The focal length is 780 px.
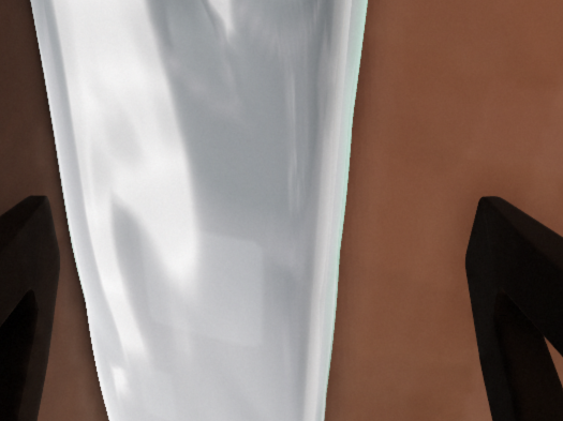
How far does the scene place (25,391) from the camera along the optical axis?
0.348ft

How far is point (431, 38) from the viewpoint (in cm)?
13.9

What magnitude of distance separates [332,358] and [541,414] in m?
0.10

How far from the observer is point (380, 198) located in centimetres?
16.4

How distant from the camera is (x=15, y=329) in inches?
4.27

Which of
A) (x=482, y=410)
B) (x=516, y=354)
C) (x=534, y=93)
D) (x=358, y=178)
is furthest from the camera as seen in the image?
(x=482, y=410)

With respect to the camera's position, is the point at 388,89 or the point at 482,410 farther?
the point at 482,410

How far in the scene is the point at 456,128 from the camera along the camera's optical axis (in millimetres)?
149

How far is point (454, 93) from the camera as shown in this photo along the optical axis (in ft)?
0.47

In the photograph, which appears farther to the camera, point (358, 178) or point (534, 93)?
point (358, 178)

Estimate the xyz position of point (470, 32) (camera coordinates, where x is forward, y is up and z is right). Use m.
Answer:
(0.136, 0.031, 0.033)

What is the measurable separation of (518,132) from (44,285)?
8.9 centimetres

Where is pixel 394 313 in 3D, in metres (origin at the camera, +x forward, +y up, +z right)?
(0.184, -0.024, 0.026)

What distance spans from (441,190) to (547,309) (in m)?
0.07

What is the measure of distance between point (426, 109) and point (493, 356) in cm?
5.3

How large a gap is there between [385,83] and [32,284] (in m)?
0.07

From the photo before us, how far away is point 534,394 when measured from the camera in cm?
10.8

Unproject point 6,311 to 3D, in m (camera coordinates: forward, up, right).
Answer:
(0.097, -0.013, -0.035)

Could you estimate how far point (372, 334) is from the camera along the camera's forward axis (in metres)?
0.19

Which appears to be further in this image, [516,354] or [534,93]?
[534,93]

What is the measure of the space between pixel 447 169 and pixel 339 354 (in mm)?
64

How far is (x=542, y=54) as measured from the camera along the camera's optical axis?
0.14m

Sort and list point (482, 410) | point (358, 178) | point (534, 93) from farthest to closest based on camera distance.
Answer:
point (482, 410) > point (358, 178) > point (534, 93)
